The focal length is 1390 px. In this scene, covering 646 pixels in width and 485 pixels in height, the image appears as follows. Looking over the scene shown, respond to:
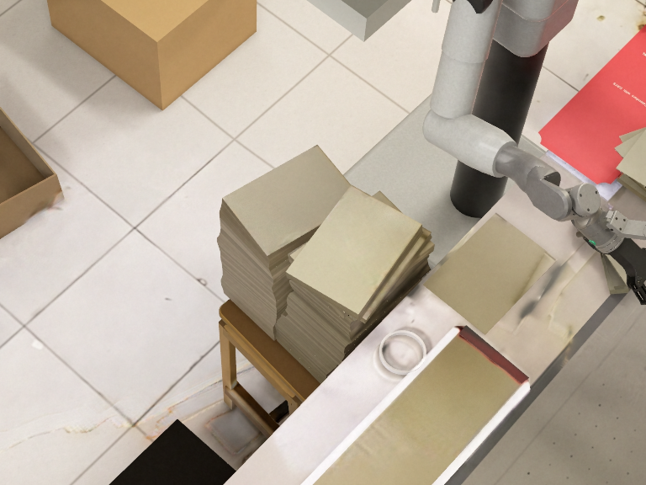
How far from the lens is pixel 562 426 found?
2592 mm

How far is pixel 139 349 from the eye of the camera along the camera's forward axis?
3522 millimetres

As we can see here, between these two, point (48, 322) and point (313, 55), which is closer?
point (48, 322)

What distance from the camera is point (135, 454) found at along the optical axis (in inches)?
133.10

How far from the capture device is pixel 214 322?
3.570 m

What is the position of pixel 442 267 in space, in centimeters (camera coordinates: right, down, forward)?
(23.7, 4.9, 275.2)

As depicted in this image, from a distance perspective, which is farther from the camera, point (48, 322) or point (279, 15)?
point (279, 15)

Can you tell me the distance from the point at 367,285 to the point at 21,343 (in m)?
1.285

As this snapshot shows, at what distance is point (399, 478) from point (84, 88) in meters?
1.833

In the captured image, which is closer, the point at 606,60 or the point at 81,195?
the point at 81,195

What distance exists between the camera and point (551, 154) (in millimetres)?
2903

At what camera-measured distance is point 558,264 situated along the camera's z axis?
2.771m

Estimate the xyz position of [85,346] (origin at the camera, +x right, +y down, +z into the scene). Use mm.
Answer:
(-602, 263, 3519)

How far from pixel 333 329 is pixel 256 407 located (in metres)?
0.660

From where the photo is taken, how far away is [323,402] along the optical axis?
2596 mm

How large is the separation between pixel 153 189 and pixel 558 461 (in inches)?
62.93

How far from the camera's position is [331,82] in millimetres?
3975
